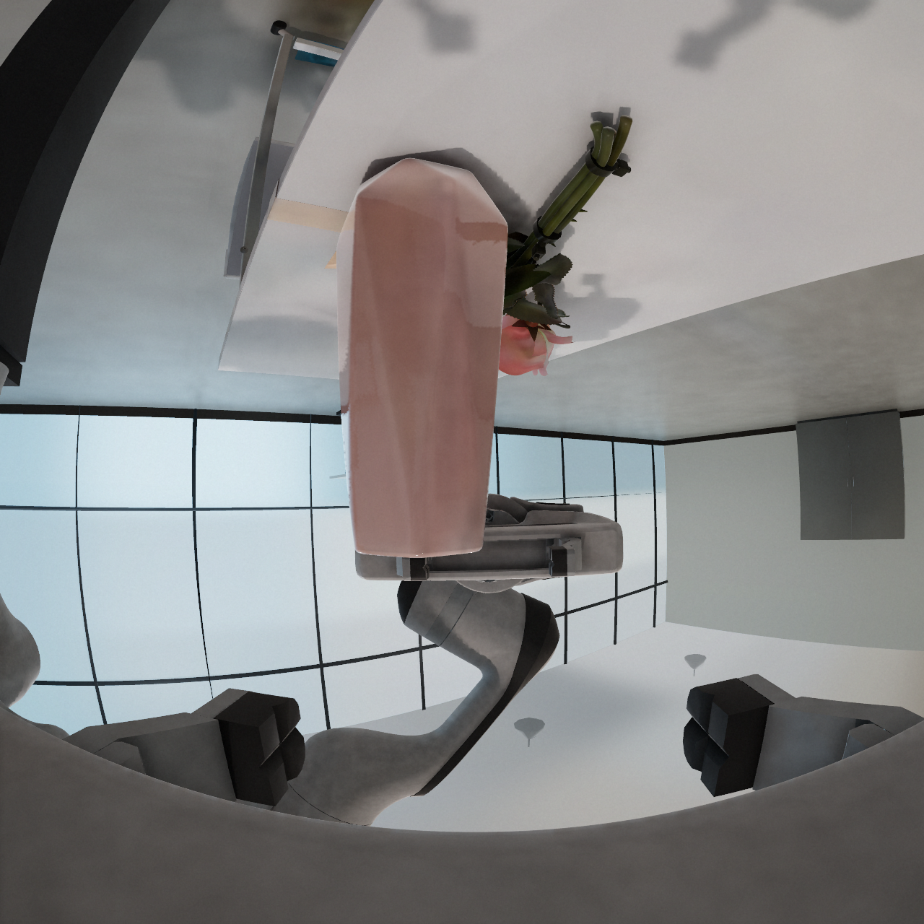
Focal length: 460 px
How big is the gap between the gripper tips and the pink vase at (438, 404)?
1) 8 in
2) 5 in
2
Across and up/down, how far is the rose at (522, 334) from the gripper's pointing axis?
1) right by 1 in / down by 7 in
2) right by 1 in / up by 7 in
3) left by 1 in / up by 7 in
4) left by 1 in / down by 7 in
2
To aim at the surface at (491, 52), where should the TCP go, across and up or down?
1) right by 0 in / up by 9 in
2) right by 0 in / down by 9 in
1
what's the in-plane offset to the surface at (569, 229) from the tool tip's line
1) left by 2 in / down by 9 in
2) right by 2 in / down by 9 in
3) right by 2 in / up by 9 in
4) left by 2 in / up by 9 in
3
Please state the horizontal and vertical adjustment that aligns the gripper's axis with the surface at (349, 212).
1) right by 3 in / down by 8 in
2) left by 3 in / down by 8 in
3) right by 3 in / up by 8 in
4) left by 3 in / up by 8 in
4
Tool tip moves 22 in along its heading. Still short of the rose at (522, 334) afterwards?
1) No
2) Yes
1
